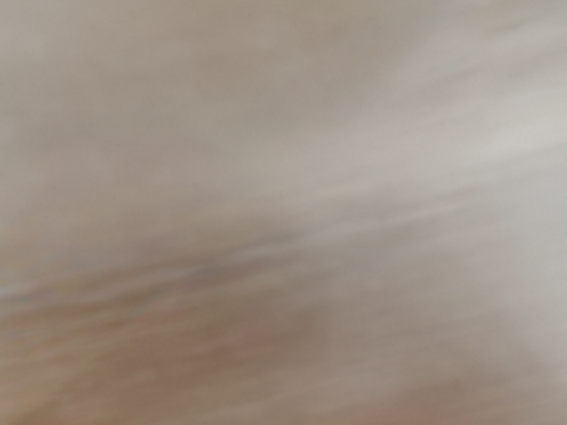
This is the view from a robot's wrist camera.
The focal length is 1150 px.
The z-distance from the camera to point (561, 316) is seven inches.
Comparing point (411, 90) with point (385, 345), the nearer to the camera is point (411, 90).
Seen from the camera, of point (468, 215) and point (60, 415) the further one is point (60, 415).
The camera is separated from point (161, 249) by six inches.
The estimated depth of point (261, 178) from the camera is six inches.
